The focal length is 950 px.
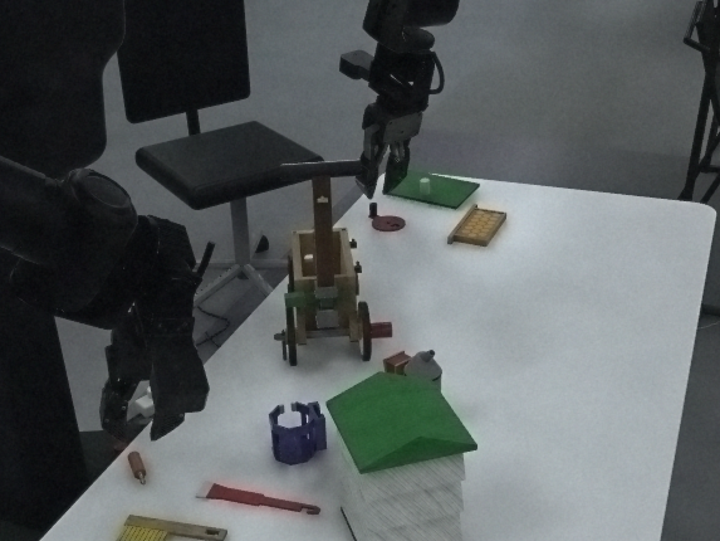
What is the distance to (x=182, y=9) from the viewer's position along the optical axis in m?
2.79

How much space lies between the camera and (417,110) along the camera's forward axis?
4.899 ft

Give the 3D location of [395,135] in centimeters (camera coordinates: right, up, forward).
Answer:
(5.4, 21.3, 153.0)

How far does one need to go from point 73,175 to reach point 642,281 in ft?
3.03

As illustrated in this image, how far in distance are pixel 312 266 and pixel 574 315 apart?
0.38 meters

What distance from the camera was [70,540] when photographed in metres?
0.96

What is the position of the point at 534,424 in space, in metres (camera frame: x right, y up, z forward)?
(0.207, -0.184, 1.134)

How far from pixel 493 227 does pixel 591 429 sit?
54.2 cm

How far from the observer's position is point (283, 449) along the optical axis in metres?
1.06

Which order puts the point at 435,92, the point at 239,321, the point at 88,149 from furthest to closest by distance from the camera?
the point at 239,321 → the point at 435,92 → the point at 88,149

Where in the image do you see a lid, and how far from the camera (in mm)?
(463, 190), 1728 mm

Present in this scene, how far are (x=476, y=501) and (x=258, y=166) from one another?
1.81 meters

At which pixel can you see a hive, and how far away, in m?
[381,466], 0.852 m

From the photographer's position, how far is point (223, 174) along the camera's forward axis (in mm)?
2648

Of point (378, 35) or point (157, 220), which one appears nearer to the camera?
point (157, 220)

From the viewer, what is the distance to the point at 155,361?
2.837ft

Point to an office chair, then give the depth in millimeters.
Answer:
(175,24), 2797 millimeters

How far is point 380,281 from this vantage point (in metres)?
1.46

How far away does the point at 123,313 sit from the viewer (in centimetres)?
87.7

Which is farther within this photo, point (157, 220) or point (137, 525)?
point (137, 525)
